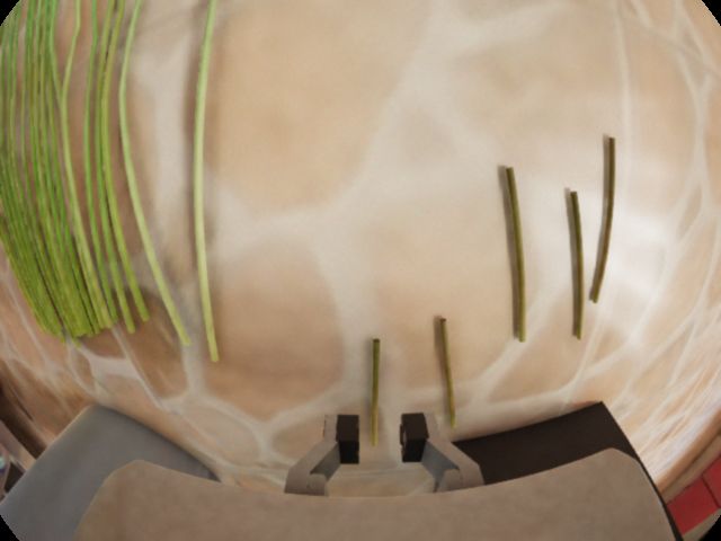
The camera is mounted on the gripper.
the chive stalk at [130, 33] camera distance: 7 centimetres
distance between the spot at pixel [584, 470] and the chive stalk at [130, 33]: 25 centimetres
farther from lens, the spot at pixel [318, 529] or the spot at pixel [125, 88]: the spot at pixel [125, 88]
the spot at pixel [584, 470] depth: 7 centimetres
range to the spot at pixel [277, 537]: 6 centimetres
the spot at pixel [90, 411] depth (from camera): 17 centimetres
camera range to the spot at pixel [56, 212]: 11 centimetres
